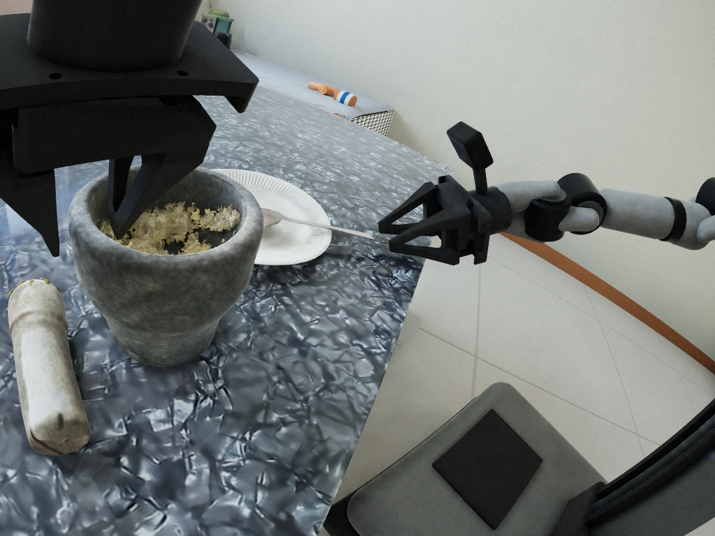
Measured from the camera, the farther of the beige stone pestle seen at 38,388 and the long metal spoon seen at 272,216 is the long metal spoon.
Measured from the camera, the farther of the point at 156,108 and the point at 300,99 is the point at 300,99.
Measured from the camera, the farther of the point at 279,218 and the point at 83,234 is the point at 279,218.
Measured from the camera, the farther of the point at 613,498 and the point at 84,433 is the point at 613,498.
